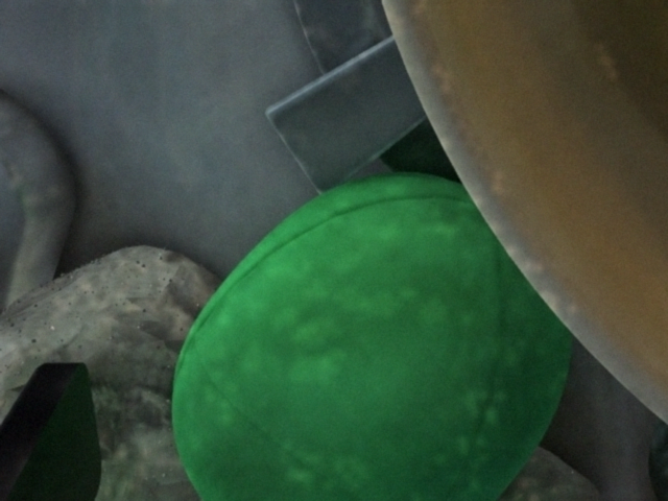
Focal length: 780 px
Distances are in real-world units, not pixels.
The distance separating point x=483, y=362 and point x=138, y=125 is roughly 10.1 centimetres.
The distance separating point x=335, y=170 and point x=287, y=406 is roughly 4.0 centimetres.
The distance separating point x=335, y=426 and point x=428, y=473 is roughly 1.4 centimetres.
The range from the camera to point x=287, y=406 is 11.0 centimetres.
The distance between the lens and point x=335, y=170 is 12.8 centimetres.
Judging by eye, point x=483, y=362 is 10.8 centimetres from the camera.
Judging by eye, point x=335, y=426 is 10.8 centimetres from the camera.
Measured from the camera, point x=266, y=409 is 11.1 centimetres away.
